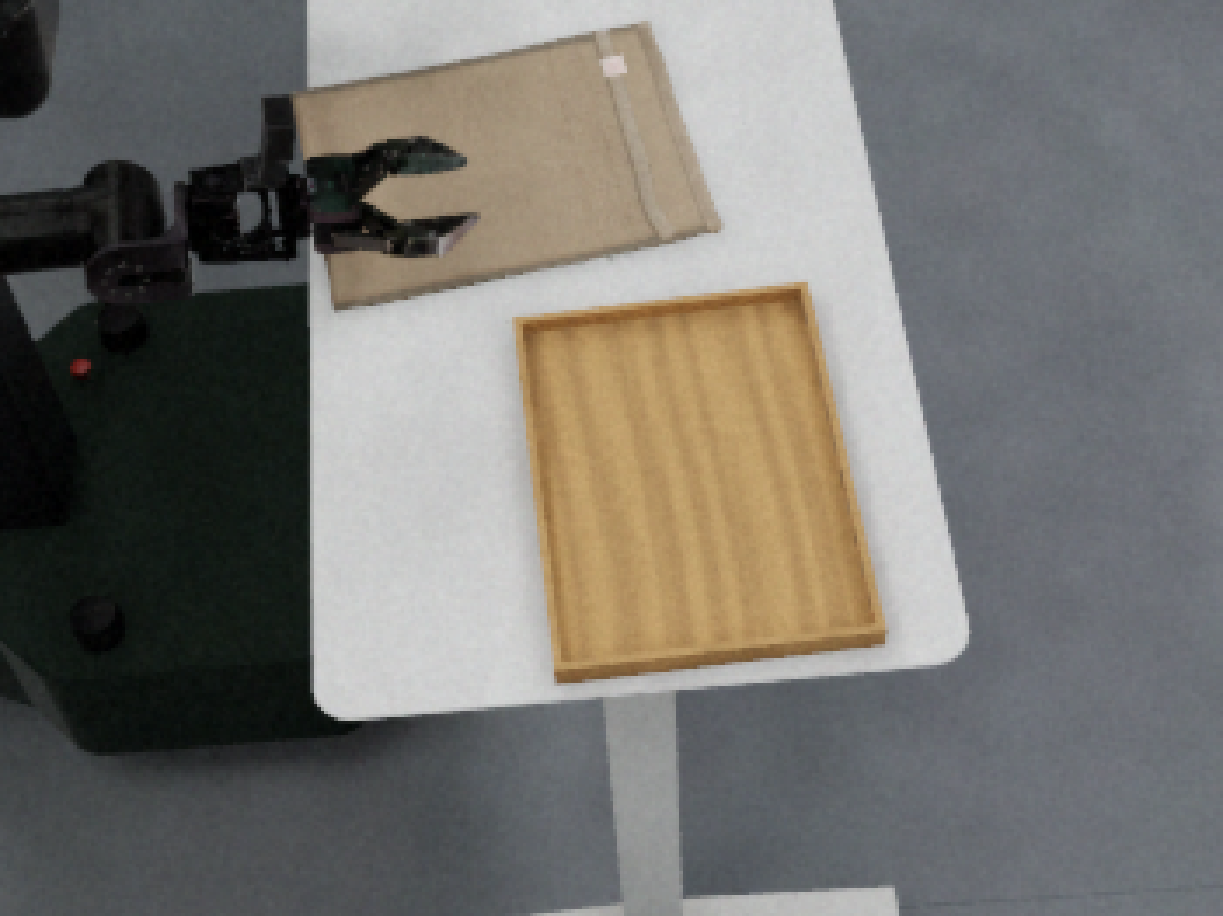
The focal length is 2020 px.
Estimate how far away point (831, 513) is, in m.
1.900
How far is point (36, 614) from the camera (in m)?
2.497
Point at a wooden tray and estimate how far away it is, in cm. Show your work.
Position in the image: (670, 524)
Endpoints: (543, 498), (836, 462)
Apparent size = sqrt((836 - 543)**2 + (498 - 462)**2) = 295 px
True size ~ 28.2 cm
Distance = focal length * true size / apparent size = 2020 * 28.2 / 295 = 193.1 cm
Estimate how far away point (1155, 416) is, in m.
2.922
